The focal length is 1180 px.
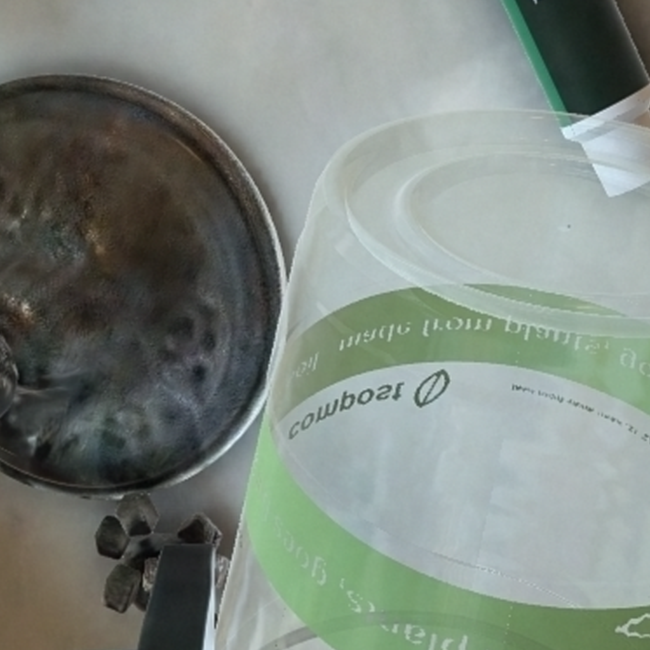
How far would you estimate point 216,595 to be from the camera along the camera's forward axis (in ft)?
0.896

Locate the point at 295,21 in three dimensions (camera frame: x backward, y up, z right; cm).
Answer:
(-23.3, 5.9, -0.6)

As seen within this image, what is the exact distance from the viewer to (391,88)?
0.232 meters

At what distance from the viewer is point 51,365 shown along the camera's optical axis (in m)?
0.229

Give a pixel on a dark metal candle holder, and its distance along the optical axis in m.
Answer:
(56, 211), 0.242 m

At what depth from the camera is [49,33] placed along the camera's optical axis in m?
0.246

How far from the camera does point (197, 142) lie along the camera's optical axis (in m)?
0.240

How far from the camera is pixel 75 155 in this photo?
241mm

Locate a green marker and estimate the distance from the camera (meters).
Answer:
(570,72), 0.207 meters

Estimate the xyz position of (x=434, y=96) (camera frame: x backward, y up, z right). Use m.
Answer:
(-0.231, 0.044, 0.021)

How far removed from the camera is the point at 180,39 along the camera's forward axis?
0.240m

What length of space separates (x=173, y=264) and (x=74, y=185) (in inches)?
1.02

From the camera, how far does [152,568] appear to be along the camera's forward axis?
0.250m
